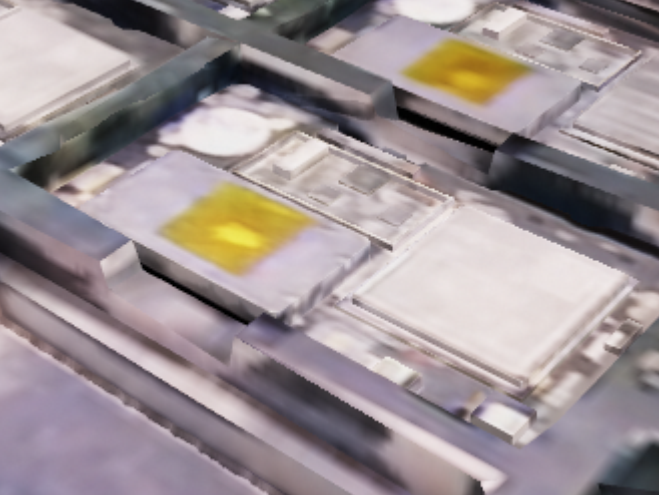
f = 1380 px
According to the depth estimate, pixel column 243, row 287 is 10 inches from the camera.
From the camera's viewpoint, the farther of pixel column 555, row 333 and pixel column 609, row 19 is pixel column 609, row 19.
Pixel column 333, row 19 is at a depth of 14 inches.
